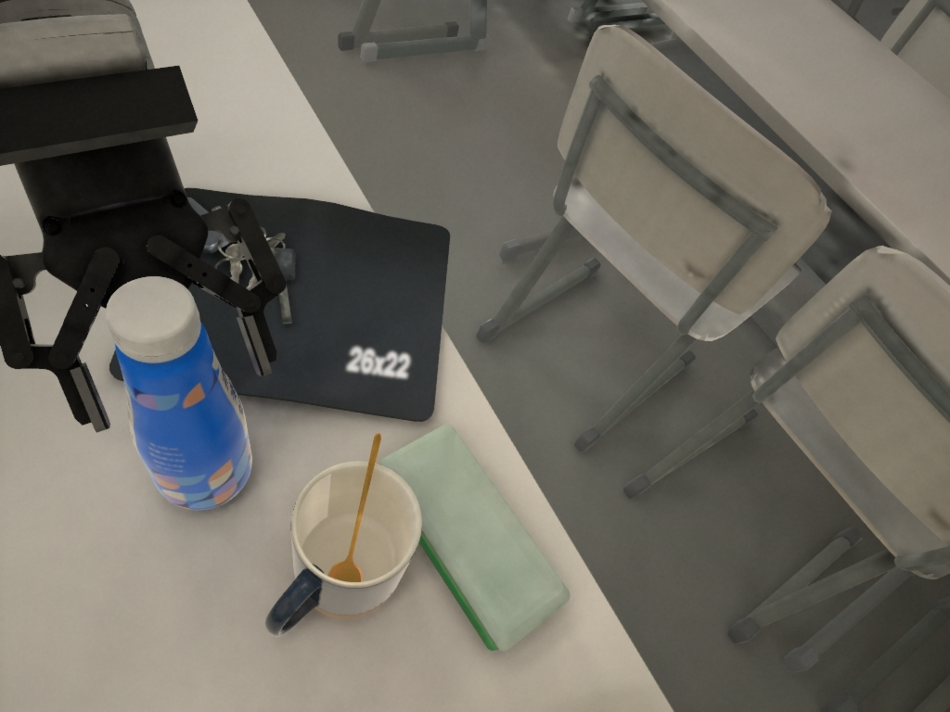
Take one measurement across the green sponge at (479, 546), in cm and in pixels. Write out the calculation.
Physical span ≈ 16.1 cm
Endpoints: (410, 443), (534, 628)
Span in pixels = sqrt((534 - 410)^2 + (628 - 443)^2) = 223 px
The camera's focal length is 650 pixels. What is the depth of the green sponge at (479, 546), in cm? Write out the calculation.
Distance from the camera = focal length * physical span / span in pixels = 650 * 16.1 / 223 = 46.9 cm
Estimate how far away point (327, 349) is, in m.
0.559
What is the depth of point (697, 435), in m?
1.320
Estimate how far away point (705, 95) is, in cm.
85.4
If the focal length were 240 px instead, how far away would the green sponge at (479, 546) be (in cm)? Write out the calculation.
Distance from the camera = focal length * physical span / span in pixels = 240 * 16.1 / 223 = 17.3 cm
